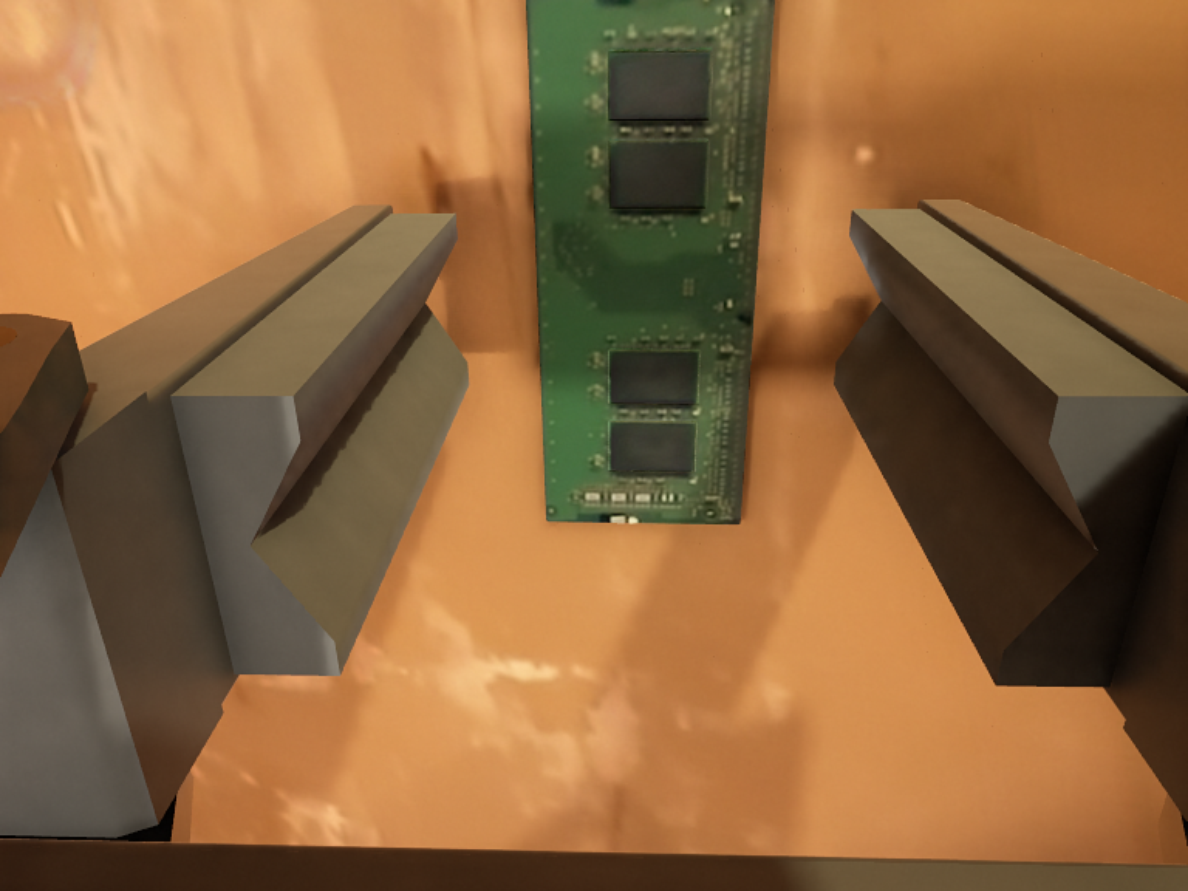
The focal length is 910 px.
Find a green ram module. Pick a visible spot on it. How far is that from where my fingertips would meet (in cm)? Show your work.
Where the fingertips would meet: at (651, 298), depth ≈ 10.9 cm
Green ram module: at (678, 194), depth ≈ 11.3 cm
Ahead = object depth - fingertip depth = 11.3 - 10.9 = 0.4 cm
Right of the fingertips ≈ 0.4 cm
Down from the fingertips ≈ -1.4 cm
Distance = √(ahead² + right² + down²) = √(0.4² + 0.4² + (-1.4)²) = 1.5 cm
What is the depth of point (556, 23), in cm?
10.6
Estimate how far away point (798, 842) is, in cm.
16.3
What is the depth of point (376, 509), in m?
0.08
